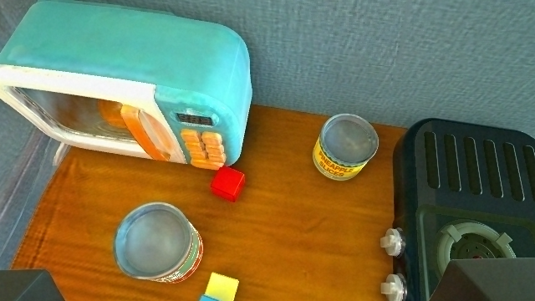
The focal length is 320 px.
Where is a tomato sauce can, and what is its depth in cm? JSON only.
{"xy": [175, 250], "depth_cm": 29.0}
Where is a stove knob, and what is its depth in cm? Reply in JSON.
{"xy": [393, 234], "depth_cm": 34.8}
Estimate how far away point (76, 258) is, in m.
0.349
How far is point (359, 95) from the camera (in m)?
0.395
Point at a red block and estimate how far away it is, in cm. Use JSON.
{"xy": [230, 189], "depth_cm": 35.9}
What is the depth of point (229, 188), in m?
0.359
